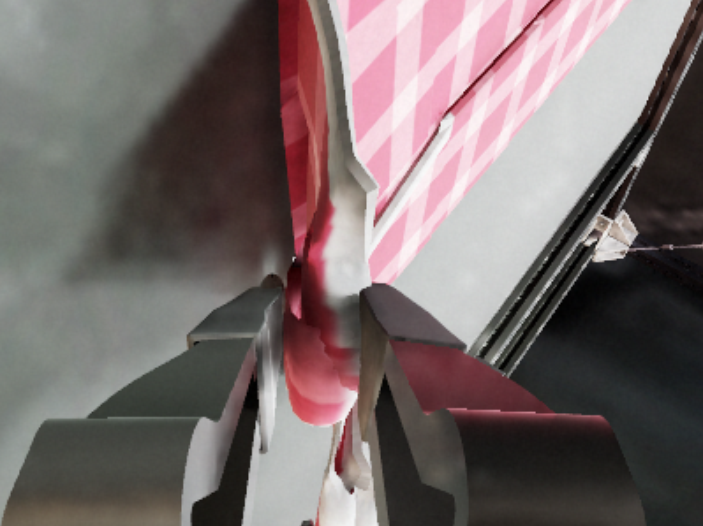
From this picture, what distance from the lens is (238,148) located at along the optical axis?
0.207 meters

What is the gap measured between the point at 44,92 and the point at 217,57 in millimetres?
47

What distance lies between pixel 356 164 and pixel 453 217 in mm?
285

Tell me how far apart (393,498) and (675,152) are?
2.734 ft

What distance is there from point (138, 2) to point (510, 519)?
0.353 feet

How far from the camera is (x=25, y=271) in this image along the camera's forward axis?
0.161 meters

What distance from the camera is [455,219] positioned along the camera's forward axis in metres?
0.431

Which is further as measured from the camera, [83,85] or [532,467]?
[83,85]

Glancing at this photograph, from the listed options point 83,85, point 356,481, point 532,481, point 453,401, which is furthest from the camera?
point 356,481

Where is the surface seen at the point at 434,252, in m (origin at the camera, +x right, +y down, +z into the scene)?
(0.041, -0.005, 0.430)

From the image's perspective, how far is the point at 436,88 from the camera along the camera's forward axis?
0.945 ft

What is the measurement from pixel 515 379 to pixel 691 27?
0.404 metres

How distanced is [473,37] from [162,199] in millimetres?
147

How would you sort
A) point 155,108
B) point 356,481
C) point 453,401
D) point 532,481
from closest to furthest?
point 532,481 → point 453,401 → point 155,108 → point 356,481

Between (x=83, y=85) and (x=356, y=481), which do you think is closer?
(x=83, y=85)

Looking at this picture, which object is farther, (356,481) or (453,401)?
(356,481)

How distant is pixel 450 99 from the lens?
0.307 m

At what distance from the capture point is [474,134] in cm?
34.2

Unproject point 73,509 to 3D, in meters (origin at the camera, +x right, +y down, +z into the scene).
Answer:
(-0.029, 0.025, 0.088)

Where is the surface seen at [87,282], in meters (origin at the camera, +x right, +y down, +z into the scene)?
(-0.056, 0.004, 0.181)

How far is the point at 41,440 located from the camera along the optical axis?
0.091m

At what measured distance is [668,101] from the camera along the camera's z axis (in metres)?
0.815

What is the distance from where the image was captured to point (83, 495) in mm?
88
